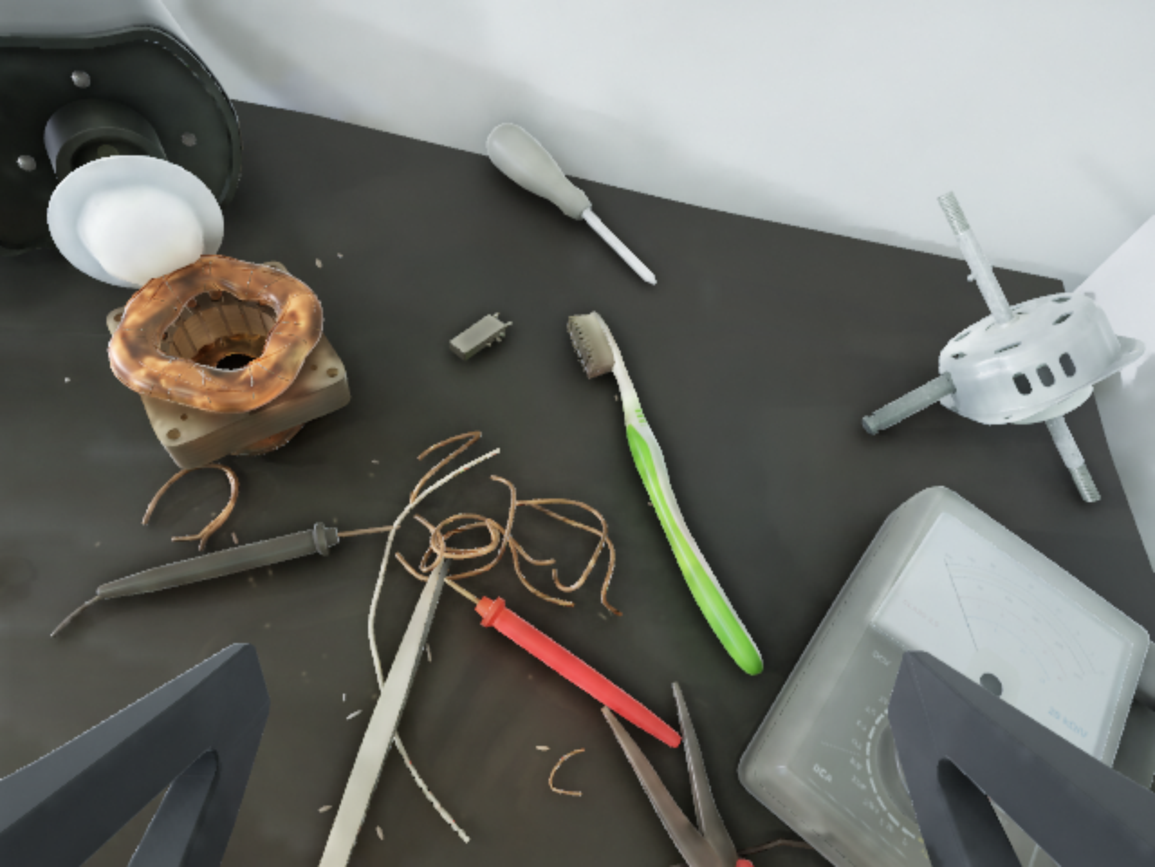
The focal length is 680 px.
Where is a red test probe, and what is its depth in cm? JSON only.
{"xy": [504, 625], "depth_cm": 27.4}
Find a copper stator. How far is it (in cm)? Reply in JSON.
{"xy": [289, 335], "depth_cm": 28.0}
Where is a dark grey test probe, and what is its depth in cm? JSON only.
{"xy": [156, 575], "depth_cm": 26.4}
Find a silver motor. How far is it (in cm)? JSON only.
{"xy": [1027, 362], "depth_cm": 31.2}
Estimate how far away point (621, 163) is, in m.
0.44
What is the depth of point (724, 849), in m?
0.25
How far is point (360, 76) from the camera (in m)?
0.41
